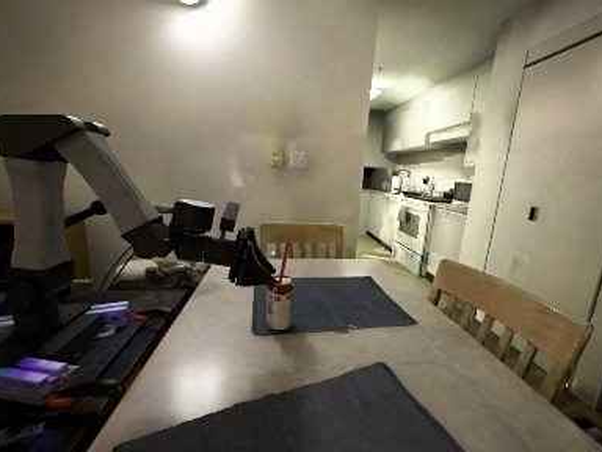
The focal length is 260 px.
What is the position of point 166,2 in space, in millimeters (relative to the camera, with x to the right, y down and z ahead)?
(-801, -1366, 1660)

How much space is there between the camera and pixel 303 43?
174.5 centimetres

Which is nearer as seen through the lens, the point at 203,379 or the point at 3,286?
the point at 203,379

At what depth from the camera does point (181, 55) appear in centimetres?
172.3

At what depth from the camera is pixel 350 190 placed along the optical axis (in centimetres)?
196.9

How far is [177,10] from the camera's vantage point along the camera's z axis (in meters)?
1.671

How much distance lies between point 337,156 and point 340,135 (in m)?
0.146

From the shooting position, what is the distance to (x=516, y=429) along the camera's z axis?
38.8 cm

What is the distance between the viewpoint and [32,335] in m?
0.536

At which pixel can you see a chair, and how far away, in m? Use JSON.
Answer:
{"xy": [549, 320], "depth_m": 0.529}

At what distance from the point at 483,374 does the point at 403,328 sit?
0.624 ft

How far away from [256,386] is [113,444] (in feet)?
0.661

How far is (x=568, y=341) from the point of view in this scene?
0.485 m

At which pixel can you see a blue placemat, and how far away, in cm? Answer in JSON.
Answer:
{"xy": [345, 306], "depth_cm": 75.7}

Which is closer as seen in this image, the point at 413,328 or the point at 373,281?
the point at 413,328

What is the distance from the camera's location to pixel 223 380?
1.605 ft

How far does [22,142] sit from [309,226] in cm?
98.1

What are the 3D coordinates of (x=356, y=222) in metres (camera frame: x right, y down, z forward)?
(0.460, -0.032, 2.023)

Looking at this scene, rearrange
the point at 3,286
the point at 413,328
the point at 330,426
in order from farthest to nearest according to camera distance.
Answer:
the point at 3,286 > the point at 413,328 > the point at 330,426
